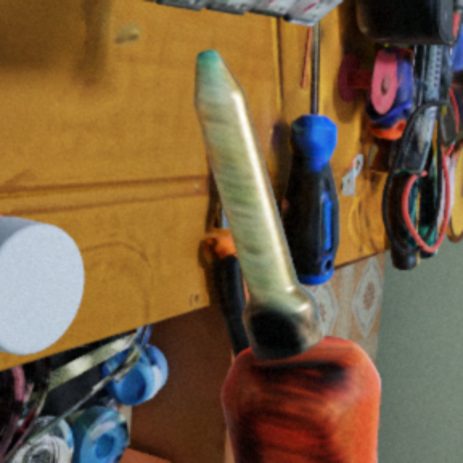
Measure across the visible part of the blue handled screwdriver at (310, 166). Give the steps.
True size ≈ 14.2 cm
Edges: (310, 41), (310, 285)
Size in pixels = 285 − 41 = 244 px
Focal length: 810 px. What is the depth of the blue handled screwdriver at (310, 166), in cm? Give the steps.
Distance from the camera = focal length × true size ÷ size in pixels = 810 × 14.2 ÷ 244 = 47.1 cm
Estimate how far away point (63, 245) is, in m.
0.208
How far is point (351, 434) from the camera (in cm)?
12.0
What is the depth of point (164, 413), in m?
0.575
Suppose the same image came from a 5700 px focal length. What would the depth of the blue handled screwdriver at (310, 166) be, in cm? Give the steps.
Distance from the camera = focal length × true size ÷ size in pixels = 5700 × 14.2 ÷ 244 = 331.7 cm
